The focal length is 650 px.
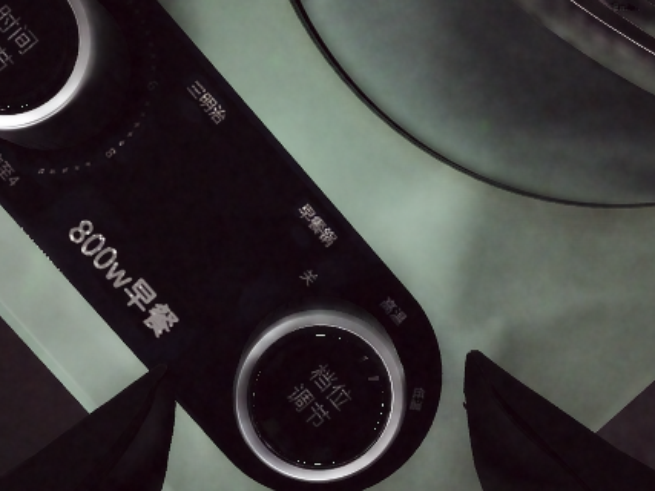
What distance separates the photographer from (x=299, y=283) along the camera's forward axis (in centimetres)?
13.8

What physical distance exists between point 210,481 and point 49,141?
0.250ft

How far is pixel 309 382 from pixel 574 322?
0.06 metres

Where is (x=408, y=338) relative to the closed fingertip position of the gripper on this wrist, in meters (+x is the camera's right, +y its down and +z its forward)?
(0.018, -0.007, 0.011)

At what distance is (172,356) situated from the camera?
0.451ft

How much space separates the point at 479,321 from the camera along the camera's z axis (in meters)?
0.14

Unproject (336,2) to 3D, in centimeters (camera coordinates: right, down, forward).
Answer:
(0.1, -3.9, 10.4)

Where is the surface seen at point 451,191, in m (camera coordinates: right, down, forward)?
(0.026, -0.012, 0.138)

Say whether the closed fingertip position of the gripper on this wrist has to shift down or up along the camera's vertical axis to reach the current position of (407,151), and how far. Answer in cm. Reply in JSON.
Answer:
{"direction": "up", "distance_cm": 4.7}

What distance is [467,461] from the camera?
0.14 m

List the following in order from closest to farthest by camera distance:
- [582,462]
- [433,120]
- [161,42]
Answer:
[582,462] < [433,120] < [161,42]

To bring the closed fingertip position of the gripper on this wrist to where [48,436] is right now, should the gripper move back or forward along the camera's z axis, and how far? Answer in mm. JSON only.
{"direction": "forward", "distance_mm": 67}

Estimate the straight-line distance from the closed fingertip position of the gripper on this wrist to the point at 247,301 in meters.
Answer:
0.02

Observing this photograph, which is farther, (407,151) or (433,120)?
(407,151)

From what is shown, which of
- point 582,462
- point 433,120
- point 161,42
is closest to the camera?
point 582,462

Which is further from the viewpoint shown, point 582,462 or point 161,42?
point 161,42

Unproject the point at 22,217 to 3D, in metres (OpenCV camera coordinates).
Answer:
(-0.063, -0.006, 0.136)

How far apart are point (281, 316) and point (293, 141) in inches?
1.51

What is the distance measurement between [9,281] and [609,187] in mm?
117

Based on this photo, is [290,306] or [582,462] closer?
[582,462]

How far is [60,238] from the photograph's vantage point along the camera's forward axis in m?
0.14

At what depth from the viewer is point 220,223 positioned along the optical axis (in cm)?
13.7

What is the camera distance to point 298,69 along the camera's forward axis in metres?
0.14

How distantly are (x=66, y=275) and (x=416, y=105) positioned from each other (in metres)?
0.08

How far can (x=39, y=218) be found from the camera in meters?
0.14

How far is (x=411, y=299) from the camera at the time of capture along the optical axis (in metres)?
0.14

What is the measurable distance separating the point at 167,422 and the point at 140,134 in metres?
0.06
